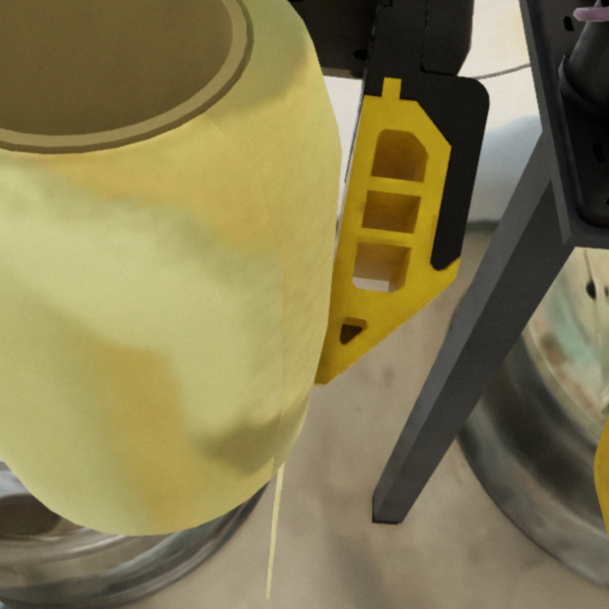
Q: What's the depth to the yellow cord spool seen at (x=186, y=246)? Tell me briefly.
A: 9.7 cm, roughly.
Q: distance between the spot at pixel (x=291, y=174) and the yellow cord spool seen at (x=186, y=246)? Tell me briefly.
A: approx 1.8 cm
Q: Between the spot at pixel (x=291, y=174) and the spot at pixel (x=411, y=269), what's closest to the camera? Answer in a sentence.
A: The spot at pixel (x=291, y=174) is nearer the lens.
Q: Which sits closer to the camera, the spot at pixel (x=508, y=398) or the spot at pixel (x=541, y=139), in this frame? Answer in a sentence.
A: The spot at pixel (x=541, y=139) is nearer the lens.
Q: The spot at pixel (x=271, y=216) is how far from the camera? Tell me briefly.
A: Looks like 10.4 cm.
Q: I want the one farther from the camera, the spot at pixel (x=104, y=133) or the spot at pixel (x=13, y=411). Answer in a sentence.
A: That would be the spot at pixel (x=13, y=411).
